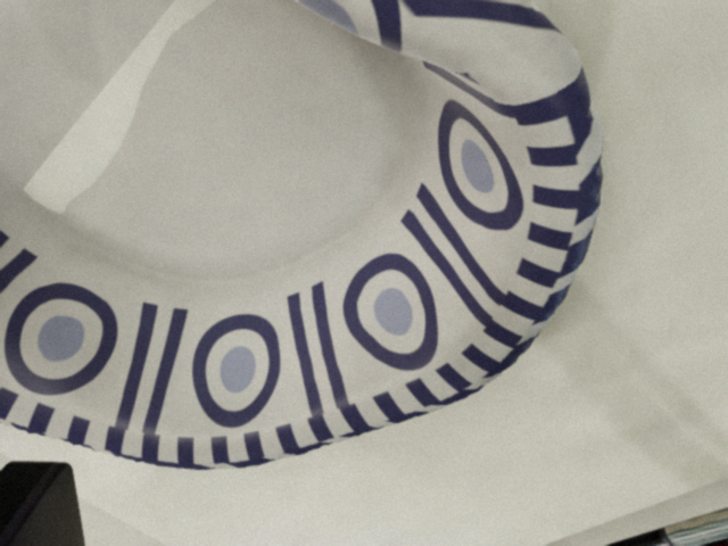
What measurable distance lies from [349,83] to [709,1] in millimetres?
65

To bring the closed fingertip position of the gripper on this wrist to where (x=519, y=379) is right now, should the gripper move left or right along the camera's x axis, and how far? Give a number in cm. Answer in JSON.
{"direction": "right", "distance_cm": 3.6}

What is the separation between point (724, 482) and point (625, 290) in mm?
83

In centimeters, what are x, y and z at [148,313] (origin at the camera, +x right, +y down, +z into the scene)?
(-5.2, 1.0, 14.8)

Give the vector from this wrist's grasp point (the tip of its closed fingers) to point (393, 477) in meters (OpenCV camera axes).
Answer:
(0.004, 0.035, 0.098)

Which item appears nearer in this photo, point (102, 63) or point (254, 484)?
point (102, 63)

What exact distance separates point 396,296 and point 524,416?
6.5 centimetres

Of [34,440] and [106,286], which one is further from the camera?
[34,440]

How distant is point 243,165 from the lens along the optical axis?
0.131 m

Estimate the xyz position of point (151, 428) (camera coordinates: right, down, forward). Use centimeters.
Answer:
(-4.8, 3.5, 13.8)

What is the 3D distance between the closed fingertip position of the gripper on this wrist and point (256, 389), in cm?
5.6

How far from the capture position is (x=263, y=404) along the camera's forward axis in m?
0.138

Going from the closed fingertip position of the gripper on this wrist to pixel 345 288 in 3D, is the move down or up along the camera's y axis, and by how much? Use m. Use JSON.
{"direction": "up", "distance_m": 0.026}

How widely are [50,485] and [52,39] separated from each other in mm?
91

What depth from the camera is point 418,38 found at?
7.6 centimetres

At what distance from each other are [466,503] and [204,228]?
4.66 inches

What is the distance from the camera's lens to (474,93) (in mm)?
89

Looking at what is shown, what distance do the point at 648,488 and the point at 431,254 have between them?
0.355 feet

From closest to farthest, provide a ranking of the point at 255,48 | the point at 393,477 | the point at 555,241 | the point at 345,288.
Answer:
the point at 555,241, the point at 255,48, the point at 345,288, the point at 393,477

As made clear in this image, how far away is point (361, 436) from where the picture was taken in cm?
18.3

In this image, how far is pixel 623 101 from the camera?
0.389 ft

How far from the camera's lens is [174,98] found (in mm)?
126

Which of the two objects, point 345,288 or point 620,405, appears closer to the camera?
point 345,288

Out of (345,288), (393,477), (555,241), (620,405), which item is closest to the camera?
(555,241)

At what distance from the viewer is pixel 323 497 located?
0.660 ft

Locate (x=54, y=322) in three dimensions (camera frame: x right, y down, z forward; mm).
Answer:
(-71, 11, 139)

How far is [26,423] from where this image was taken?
0.135 metres
